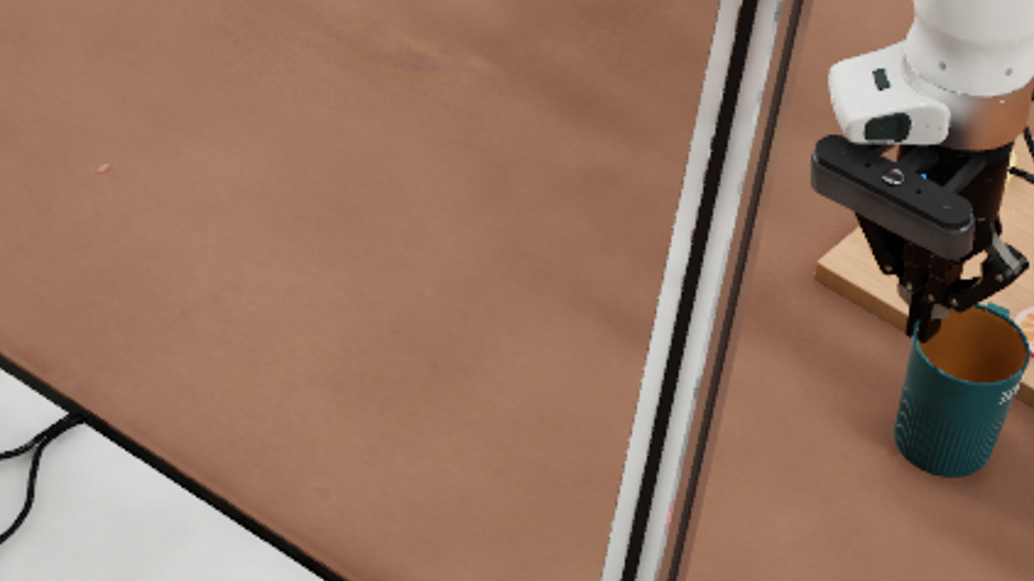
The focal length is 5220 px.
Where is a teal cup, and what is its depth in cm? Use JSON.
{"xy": [942, 395], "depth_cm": 352.5}
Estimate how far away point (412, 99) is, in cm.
379.6
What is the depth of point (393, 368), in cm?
356.7
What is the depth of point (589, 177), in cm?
376.2
